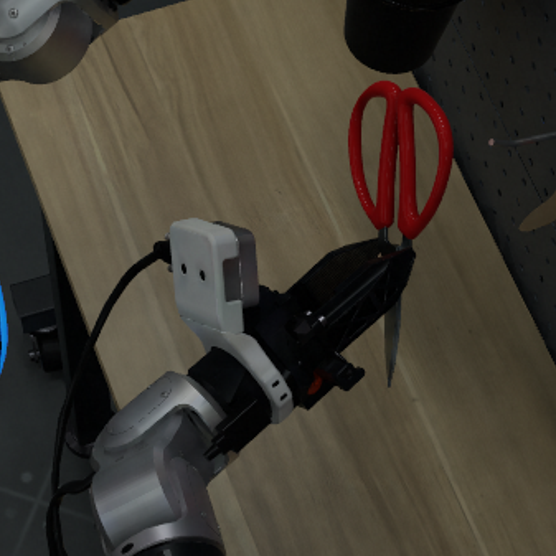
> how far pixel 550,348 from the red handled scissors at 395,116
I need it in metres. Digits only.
0.3
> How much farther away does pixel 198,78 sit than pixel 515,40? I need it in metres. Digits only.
0.2
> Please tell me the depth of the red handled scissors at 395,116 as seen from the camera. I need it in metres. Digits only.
1.0
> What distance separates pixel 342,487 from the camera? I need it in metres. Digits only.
1.2
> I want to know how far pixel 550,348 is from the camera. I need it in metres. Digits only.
1.3
